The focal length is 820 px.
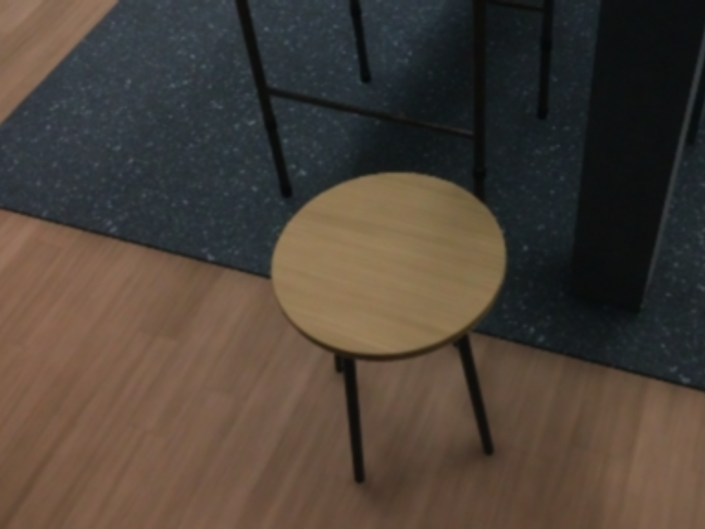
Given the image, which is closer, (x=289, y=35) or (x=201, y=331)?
(x=201, y=331)

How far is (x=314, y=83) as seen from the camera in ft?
7.06

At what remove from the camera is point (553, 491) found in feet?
4.55

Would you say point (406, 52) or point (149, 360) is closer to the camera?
point (149, 360)

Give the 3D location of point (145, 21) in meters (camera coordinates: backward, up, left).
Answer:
(-2.445, 0.719, 0.610)

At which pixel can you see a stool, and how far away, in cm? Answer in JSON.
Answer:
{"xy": [410, 263], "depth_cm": 116.8}

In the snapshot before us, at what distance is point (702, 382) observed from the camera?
1.46 meters

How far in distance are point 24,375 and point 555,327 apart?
3.514 ft

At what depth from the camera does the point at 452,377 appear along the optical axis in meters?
1.55

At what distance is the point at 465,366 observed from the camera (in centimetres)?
125.6

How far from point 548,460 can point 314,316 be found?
21.94 inches

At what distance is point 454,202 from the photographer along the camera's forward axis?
1231 mm

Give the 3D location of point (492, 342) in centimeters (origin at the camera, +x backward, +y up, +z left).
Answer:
(-159.0, -15.2, -27.3)

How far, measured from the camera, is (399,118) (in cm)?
156.4

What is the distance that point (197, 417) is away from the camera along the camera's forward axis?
157.4 centimetres

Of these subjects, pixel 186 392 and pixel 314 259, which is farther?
pixel 186 392

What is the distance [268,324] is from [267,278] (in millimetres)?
121

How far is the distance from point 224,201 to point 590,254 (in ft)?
2.80
